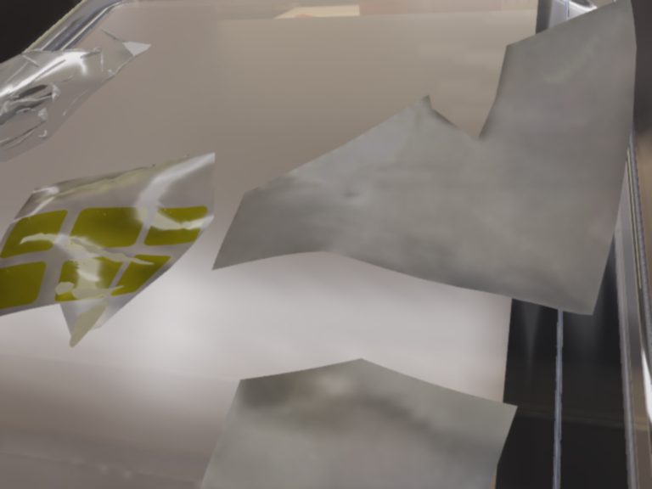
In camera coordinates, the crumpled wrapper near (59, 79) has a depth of 9.2 inches.
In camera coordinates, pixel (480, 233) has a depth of 6.3 inches.
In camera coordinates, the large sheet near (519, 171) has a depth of 6.8 inches.
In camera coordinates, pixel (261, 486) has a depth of 4.7 inches.
